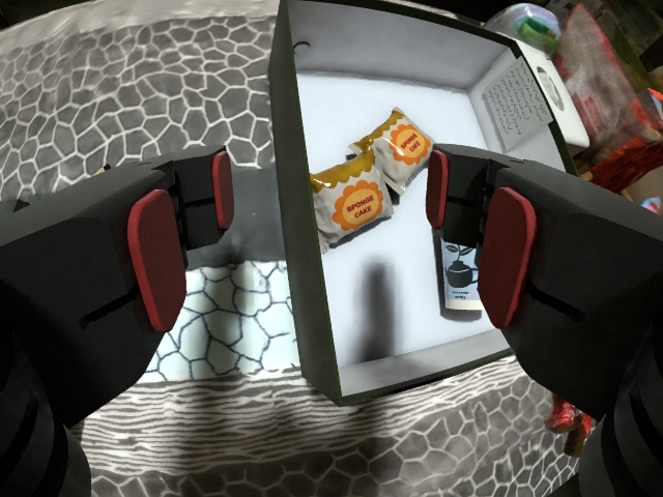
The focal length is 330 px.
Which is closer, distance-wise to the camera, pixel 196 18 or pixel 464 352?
pixel 464 352

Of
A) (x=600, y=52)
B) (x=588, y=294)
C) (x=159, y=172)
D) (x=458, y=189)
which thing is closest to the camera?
(x=588, y=294)

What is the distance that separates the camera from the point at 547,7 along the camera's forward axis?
3.821ft

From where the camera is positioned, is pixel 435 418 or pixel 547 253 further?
pixel 435 418

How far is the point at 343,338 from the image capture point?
0.29 m

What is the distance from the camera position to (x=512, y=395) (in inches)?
12.90

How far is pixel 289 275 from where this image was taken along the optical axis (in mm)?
284

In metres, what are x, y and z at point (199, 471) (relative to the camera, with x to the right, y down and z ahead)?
(-0.118, 0.199, 0.232)

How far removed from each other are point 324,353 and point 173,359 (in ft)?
0.50

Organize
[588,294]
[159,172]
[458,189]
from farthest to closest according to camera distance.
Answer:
[458,189], [159,172], [588,294]

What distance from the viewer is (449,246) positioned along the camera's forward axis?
11.84 inches

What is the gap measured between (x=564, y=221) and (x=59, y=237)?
0.306 ft

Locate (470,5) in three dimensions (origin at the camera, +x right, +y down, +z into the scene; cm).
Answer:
(52.7, -92.0, 93.5)

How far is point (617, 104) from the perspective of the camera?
0.919 feet

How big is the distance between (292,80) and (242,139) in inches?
4.85

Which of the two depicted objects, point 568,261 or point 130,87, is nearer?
point 568,261

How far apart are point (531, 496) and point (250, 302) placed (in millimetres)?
456

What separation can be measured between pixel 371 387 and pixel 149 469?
0.730 feet

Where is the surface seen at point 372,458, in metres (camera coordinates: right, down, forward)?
(0.040, 0.203, 0.273)

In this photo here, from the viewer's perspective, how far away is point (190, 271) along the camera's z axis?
0.896 feet

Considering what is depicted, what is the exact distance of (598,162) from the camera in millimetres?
337

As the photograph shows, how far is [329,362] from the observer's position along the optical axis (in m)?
0.17

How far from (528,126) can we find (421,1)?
966 millimetres
